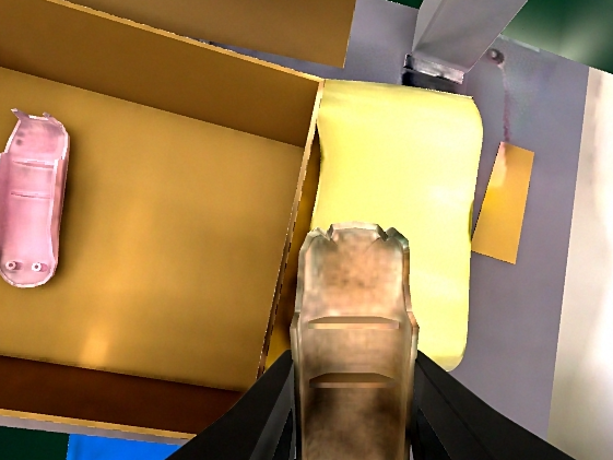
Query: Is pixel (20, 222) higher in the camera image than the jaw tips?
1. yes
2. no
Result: 1. yes
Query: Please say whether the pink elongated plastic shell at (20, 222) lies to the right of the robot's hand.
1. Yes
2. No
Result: 2. No
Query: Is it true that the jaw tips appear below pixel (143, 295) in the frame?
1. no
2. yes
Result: 2. yes
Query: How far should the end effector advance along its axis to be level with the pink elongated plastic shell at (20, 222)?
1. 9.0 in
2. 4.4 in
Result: 2. 4.4 in
